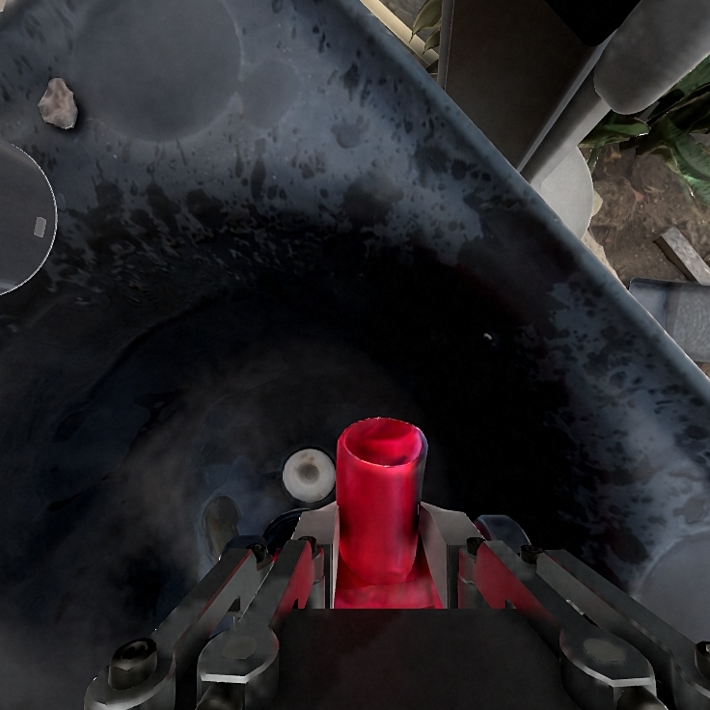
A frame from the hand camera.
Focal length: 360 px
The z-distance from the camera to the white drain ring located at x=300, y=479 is 40.5 cm.
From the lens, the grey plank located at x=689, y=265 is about 125.0 cm away.
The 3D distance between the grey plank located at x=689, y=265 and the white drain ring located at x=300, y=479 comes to 156.6 cm.
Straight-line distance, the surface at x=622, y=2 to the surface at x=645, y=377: 28.4 cm.
